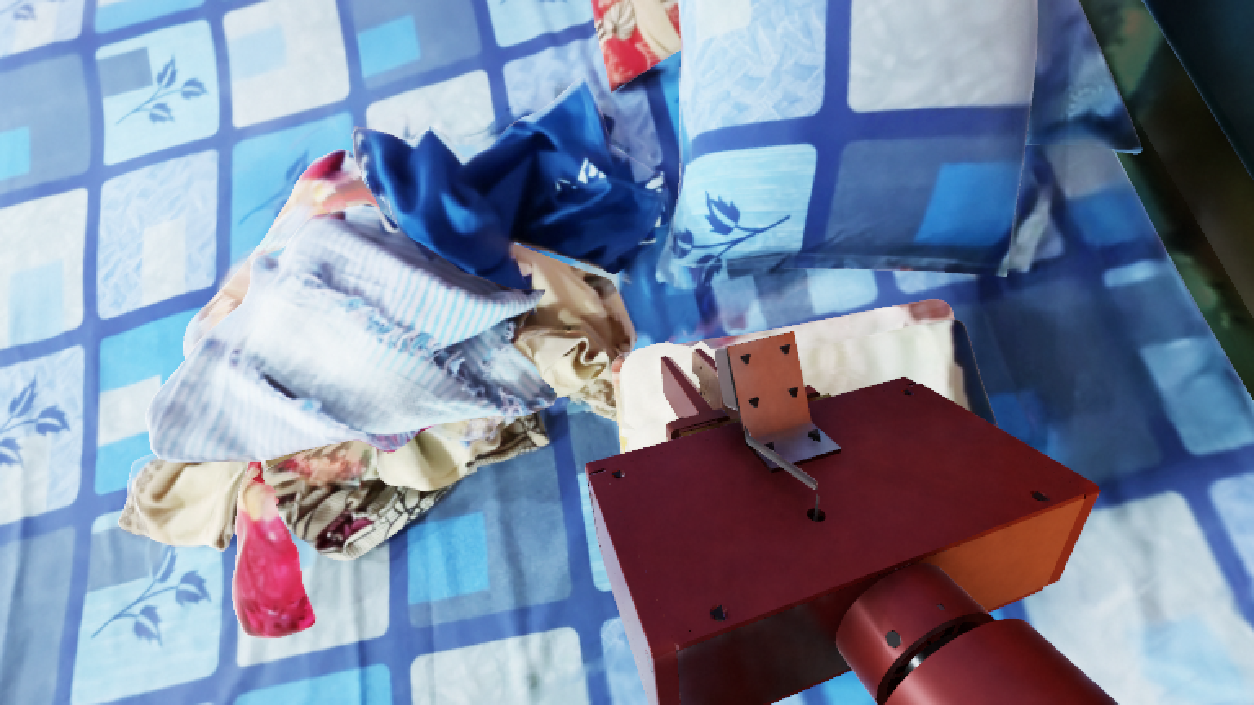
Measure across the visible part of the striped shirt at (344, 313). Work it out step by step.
Physical span ≈ 23.4 cm
Endpoints: (338, 210), (353, 440)
Apparent span = √((353 − 338)² + (440 − 210)²) = 230 px
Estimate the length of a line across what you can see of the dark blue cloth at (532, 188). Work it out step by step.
Physical span ≈ 29.4 cm
Endpoints: (393, 219), (644, 165)
Apparent span = √((644 − 393)² + (219 − 165)²) = 257 px
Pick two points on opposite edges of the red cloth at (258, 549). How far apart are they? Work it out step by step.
Physical span ≈ 16.3 cm
Endpoints: (241, 485), (282, 637)
Apparent span = √((282 − 241)² + (637 − 485)²) = 157 px
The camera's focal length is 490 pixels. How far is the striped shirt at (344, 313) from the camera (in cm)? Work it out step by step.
Depth = focal length × physical span ÷ apparent span = 490 × 23.4 ÷ 230 = 49.9 cm
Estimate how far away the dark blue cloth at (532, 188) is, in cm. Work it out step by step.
Depth = focal length × physical span ÷ apparent span = 490 × 29.4 ÷ 257 = 56.1 cm
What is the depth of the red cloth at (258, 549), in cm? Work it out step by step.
Depth = focal length × physical span ÷ apparent span = 490 × 16.3 ÷ 157 = 50.9 cm
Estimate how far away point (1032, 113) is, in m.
0.549
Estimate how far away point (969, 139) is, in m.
0.463
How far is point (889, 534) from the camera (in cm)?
13.7
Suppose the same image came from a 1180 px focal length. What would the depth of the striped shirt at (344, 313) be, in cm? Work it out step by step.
Depth = focal length × physical span ÷ apparent span = 1180 × 23.4 ÷ 230 = 120.1 cm
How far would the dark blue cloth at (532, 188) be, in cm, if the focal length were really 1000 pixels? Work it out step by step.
Depth = focal length × physical span ÷ apparent span = 1000 × 29.4 ÷ 257 = 114.4 cm
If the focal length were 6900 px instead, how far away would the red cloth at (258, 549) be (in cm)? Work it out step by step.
Depth = focal length × physical span ÷ apparent span = 6900 × 16.3 ÷ 157 = 716.4 cm
